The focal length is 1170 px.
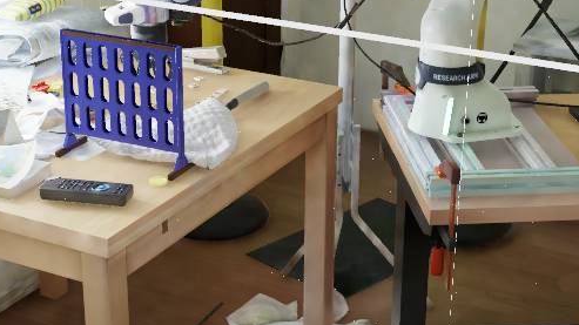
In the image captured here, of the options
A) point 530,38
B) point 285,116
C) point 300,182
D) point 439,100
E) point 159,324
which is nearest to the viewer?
point 439,100

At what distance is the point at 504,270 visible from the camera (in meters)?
3.430

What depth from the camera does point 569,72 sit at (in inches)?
154.36

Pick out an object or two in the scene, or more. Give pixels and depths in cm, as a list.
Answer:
- black remote control (106,191): 203.5 cm
- cloth (274,307): 313.2 cm
- blue gameboard (114,95): 217.6 cm
- white towel (215,147): 228.4 cm

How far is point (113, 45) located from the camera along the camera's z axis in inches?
84.17

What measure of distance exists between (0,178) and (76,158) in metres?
0.187

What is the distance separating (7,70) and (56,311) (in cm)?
78.1

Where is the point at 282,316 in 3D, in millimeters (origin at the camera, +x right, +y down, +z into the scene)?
(-19, 411, 3121)

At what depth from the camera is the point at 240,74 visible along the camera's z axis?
273.1cm

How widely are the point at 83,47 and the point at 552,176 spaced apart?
0.897m

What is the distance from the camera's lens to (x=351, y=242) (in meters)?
3.585

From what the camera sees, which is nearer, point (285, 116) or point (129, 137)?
point (129, 137)

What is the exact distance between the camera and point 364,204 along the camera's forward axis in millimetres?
3844

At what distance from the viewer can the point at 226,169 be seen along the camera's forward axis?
87.96 inches

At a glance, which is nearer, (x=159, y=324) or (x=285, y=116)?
(x=285, y=116)

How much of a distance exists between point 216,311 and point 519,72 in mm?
1231

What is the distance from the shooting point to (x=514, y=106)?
2.575 meters

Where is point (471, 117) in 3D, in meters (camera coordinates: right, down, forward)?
(0.354, -0.087, 2.270)
